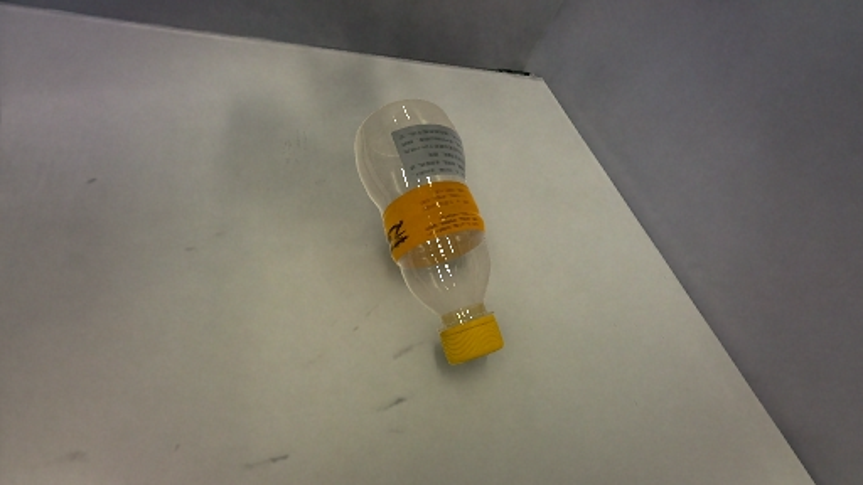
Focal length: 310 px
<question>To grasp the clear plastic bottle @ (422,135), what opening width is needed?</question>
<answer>52 mm.</answer>
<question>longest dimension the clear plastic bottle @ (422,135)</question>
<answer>129 mm.</answer>
